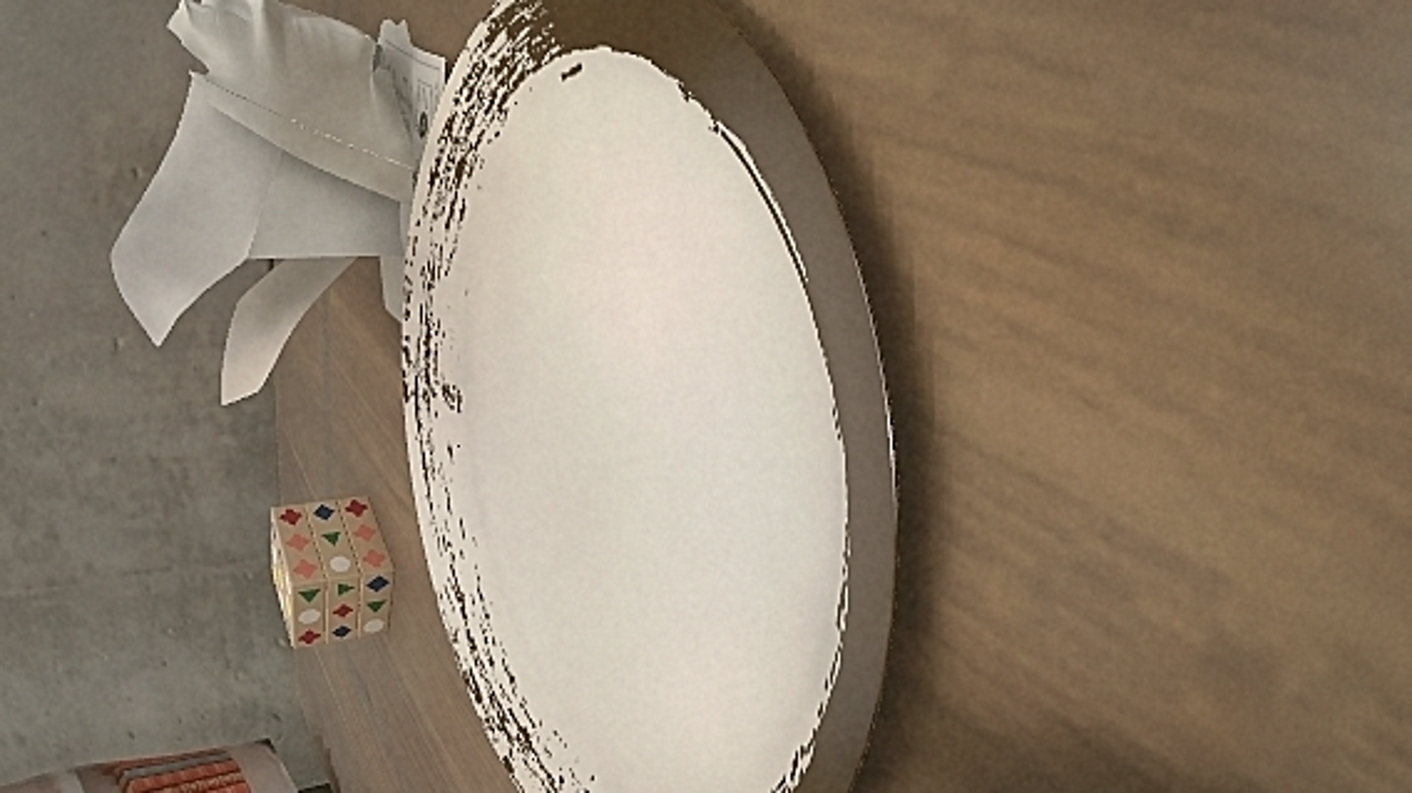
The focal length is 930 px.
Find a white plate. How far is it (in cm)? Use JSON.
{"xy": [620, 481], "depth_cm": 24.4}
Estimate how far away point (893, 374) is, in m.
0.158
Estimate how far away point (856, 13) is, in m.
0.156
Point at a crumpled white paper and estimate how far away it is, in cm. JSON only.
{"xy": [304, 167], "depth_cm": 31.3}
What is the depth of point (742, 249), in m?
0.190
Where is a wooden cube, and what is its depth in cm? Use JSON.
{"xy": [339, 580], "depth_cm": 45.2}
